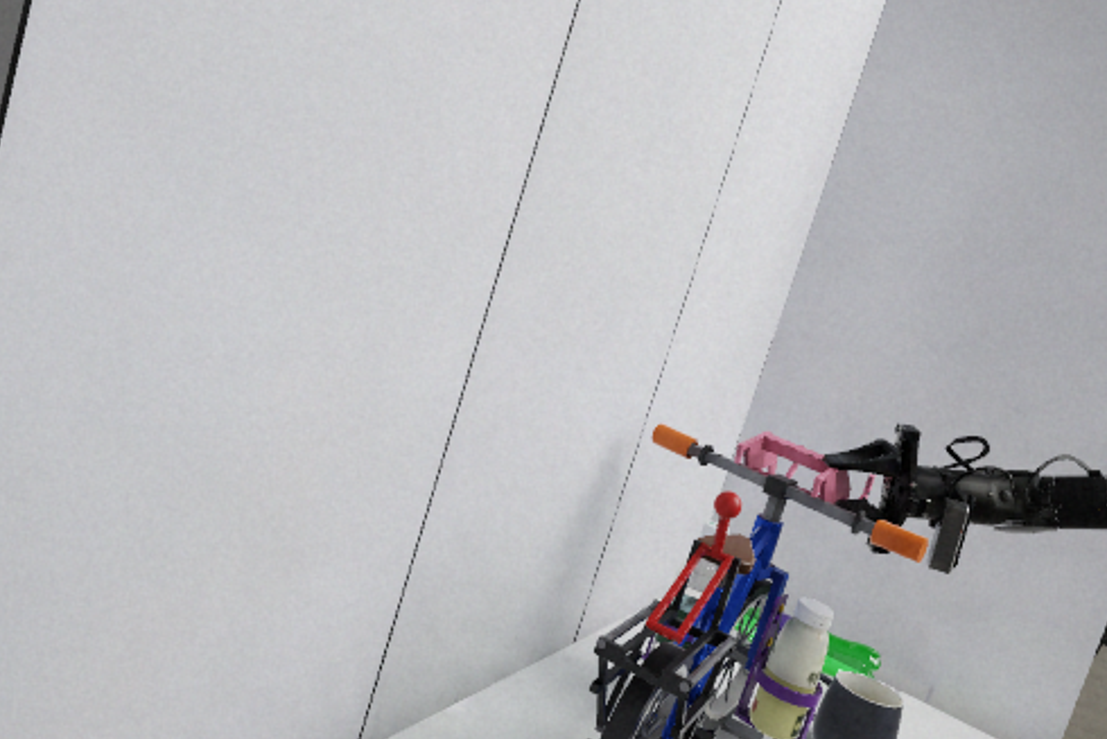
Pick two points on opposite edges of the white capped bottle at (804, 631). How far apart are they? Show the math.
True size: about 9.4 cm
Edge pixels: (787, 686), (815, 601)
Size in pixels = sqrt((815 - 787)^2 + (686 - 601)^2) = 89 px
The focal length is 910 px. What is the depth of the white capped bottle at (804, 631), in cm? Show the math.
Distance = focal length * true size / size in pixels = 910 * 9.4 / 89 = 96.1 cm
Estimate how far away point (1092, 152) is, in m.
1.27
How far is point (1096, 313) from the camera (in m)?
1.26
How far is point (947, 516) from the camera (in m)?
0.91
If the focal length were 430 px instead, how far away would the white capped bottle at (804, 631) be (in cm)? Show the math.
Distance = focal length * true size / size in pixels = 430 * 9.4 / 89 = 45.4 cm
